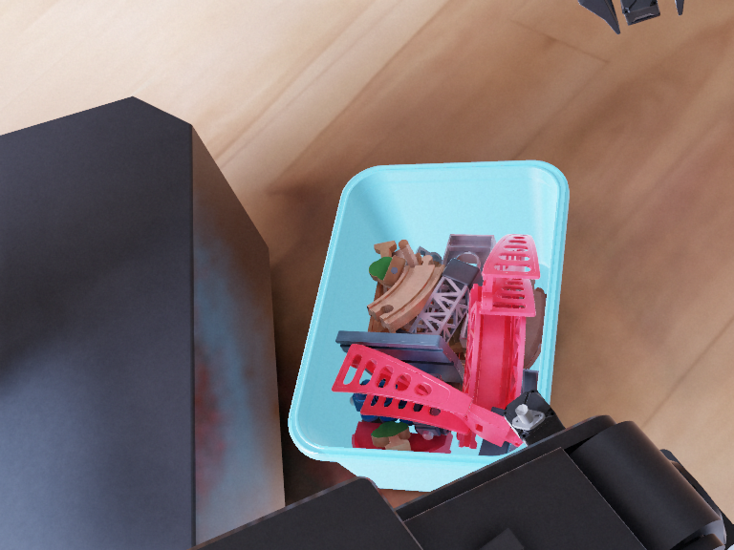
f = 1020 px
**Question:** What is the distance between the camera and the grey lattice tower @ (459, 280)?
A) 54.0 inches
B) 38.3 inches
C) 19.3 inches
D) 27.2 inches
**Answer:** B) 38.3 inches

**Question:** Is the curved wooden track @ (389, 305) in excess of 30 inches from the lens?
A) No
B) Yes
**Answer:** B) Yes

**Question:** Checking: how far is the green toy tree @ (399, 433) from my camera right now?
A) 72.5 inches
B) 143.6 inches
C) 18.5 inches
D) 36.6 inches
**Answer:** D) 36.6 inches

